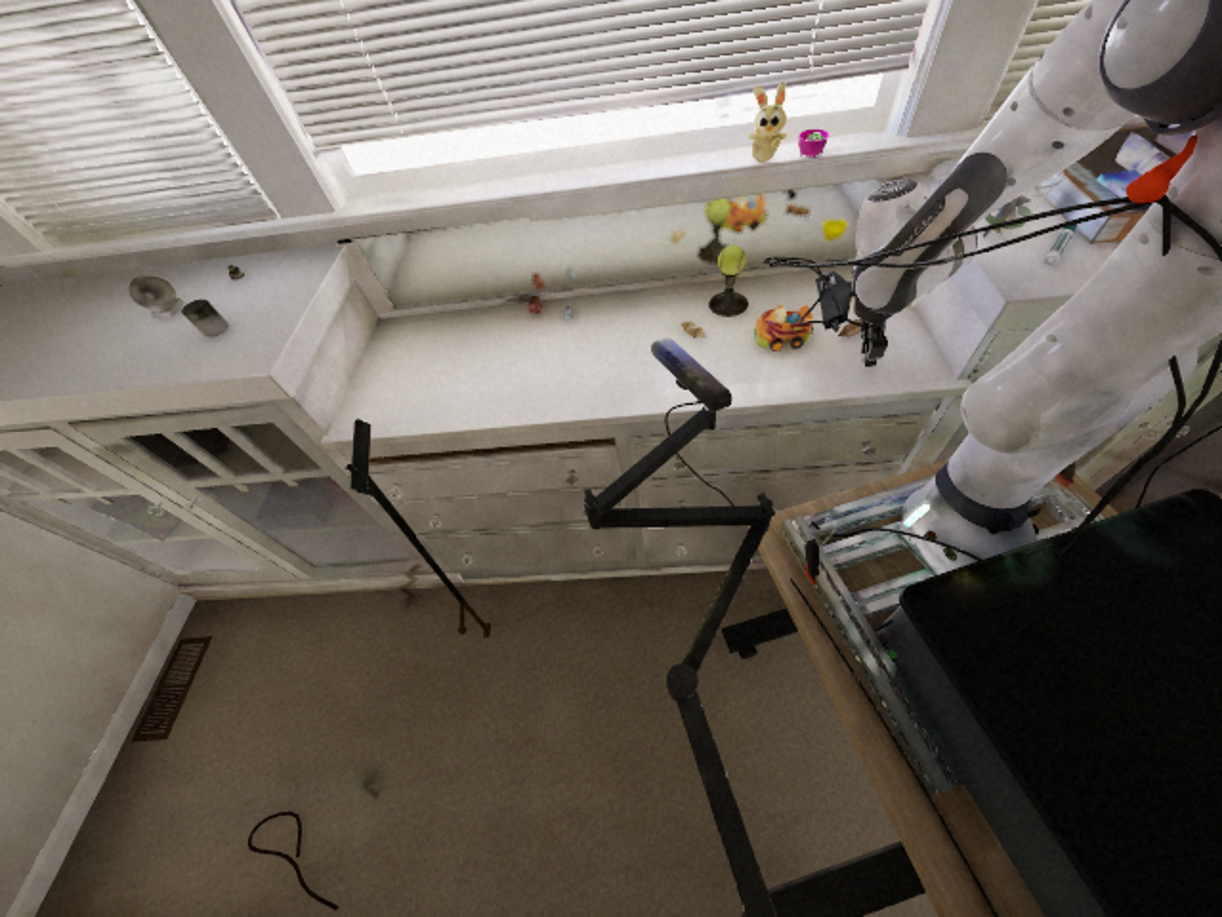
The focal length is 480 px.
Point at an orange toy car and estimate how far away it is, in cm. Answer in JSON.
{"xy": [791, 331], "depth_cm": 105.3}
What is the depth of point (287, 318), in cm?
100.7
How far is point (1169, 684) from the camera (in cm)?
52.2
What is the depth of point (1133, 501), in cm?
139.3
